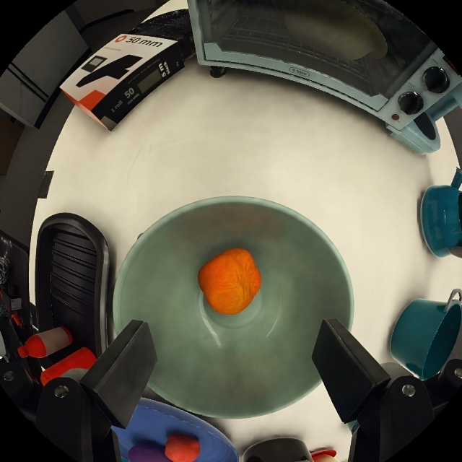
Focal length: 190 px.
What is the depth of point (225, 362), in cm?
15.4
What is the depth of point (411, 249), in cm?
19.6
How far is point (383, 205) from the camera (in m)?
0.203
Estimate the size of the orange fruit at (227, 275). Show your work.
Physical span ≈ 4.9 cm
Edges: (217, 254), (244, 308)
Apparent span = sqrt((244 - 217)^2 + (308 - 254)^2) = 60 px
